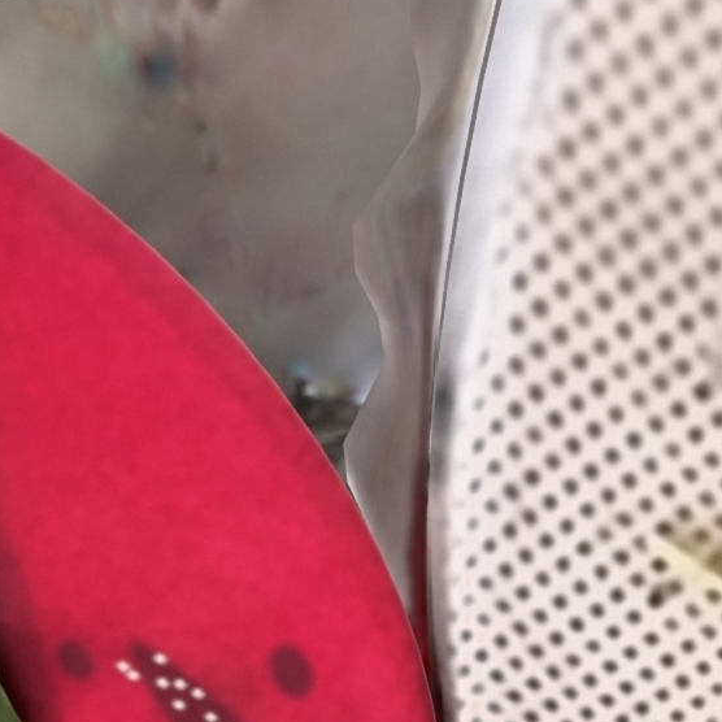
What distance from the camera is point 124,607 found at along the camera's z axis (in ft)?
0.623

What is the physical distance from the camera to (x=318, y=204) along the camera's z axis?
39.01 inches

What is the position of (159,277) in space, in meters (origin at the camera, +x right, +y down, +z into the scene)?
(-0.051, -0.021, 0.185)

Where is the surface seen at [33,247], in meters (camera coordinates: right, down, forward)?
(-0.080, -0.028, 0.177)

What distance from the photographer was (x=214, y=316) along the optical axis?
193 mm

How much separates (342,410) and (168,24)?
52.4 centimetres

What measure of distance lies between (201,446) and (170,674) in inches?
2.65

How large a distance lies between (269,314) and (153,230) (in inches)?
7.24

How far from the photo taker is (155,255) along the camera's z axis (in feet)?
0.620

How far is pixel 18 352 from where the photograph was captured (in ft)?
0.586

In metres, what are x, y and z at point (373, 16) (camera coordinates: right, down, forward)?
(0.007, -0.407, 0.976)

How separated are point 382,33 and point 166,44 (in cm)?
26.1

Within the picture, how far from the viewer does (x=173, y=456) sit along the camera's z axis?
18.7cm

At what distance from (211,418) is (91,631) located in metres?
0.069

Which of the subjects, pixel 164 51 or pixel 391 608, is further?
pixel 164 51

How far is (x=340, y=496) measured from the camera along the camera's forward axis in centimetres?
19.9

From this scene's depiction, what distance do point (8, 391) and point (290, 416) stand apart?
73 millimetres

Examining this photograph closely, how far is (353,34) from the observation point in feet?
3.199

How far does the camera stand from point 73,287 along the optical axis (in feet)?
0.588

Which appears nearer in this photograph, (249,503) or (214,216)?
(249,503)
